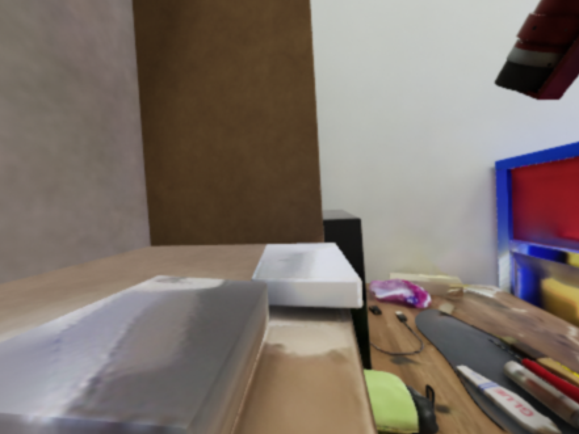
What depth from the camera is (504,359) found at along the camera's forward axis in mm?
367

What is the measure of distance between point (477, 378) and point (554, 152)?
0.499 m

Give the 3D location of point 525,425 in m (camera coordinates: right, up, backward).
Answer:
(0.254, -0.224, -0.268)

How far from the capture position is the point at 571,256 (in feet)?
1.581

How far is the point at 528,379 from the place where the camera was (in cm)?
31.1

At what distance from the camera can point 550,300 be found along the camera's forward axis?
1.960 ft

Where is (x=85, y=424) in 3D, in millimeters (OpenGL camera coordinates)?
(-20, -20, -21)

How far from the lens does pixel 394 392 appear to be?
26.8 cm

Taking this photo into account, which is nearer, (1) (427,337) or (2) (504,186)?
(1) (427,337)

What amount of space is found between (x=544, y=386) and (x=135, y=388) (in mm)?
461

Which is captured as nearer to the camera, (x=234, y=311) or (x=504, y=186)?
(x=234, y=311)

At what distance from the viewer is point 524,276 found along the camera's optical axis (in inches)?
25.89

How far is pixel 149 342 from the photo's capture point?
33mm

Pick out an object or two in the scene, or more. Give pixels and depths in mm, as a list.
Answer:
- white glue tube (479, 382): 325 mm
- white box (296, 272): 66 mm
- pink plastic bag (405, 293): 564 mm

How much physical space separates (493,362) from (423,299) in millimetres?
195

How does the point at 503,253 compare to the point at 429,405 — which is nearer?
the point at 429,405

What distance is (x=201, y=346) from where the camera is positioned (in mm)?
32

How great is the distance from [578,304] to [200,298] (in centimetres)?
83.1
